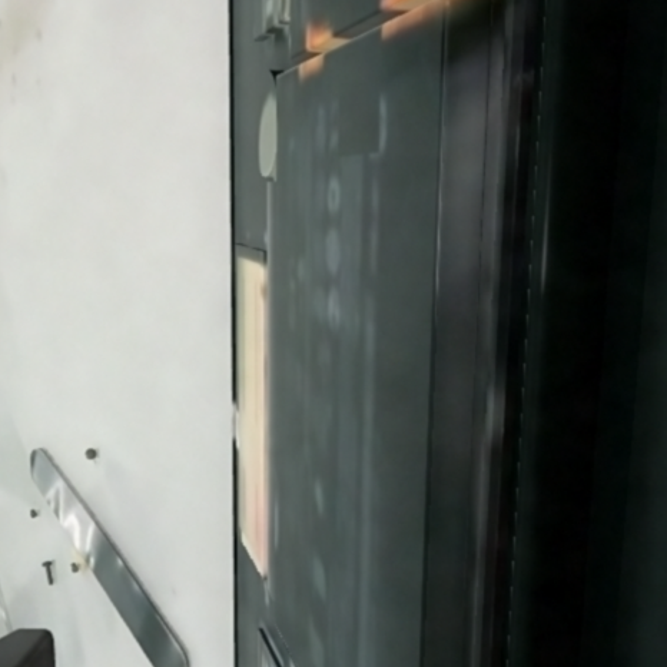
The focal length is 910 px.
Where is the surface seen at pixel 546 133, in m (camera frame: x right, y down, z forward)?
(0.019, -0.018, 0.088)

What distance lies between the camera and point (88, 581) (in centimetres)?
33.9

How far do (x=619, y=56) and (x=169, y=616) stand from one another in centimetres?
25.8

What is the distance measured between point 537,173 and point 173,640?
9.80 inches

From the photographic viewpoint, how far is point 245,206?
210 mm

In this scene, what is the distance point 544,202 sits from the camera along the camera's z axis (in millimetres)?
89

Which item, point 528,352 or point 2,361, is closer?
point 528,352

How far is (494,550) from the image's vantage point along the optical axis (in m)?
0.098

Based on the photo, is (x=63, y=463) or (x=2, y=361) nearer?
(x=63, y=463)

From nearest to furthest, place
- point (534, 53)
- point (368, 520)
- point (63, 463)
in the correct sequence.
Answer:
point (534, 53) → point (368, 520) → point (63, 463)

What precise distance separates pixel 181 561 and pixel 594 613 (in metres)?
0.215

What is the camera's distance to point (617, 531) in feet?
0.304

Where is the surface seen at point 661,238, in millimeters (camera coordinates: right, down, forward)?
(29, -8, 85)

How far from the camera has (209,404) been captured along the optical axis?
27.2 centimetres

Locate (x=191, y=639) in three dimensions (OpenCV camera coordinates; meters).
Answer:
(-0.047, 0.101, 0.293)

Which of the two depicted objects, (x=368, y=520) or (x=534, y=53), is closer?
(x=534, y=53)

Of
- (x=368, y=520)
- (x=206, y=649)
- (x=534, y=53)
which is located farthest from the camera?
(x=206, y=649)

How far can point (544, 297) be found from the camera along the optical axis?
0.294ft

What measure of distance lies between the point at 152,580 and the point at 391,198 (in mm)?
232

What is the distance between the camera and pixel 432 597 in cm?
10.4

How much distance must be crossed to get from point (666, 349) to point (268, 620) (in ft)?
0.466

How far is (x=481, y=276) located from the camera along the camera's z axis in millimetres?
99

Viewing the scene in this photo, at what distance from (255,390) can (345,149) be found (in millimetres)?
87
